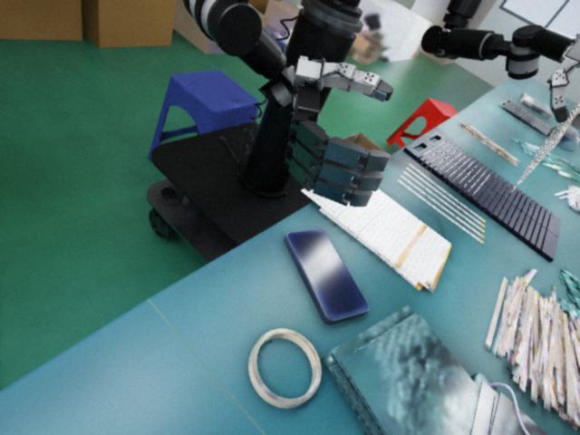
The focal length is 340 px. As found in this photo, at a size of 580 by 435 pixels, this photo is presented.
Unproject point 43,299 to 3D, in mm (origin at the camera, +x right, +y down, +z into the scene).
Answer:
(-766, 255, 1055)

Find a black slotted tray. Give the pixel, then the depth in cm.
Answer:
(535, 232), 89.5 cm

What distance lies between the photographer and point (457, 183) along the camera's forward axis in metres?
0.927

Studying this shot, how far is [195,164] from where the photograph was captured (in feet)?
3.694

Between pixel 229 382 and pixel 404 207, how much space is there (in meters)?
0.547

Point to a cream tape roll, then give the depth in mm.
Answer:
(277,333), 424 mm

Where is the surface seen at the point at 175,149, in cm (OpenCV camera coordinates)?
(-38.5, -22.7, 113.9)

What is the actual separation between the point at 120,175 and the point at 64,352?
4.365ft

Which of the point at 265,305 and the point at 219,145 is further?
the point at 219,145

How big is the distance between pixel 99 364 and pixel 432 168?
88.7cm

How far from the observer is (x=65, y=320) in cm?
103.8

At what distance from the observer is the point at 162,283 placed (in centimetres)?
123.6

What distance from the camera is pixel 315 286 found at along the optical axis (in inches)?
19.47

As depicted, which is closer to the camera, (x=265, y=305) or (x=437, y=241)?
(x=265, y=305)

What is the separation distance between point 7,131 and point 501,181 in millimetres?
1927

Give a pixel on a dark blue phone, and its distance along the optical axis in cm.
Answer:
[311,246], 54.9 cm

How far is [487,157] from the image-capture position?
3.951 ft

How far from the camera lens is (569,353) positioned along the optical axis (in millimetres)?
592

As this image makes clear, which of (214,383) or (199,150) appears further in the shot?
(199,150)

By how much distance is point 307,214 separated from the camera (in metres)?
0.626
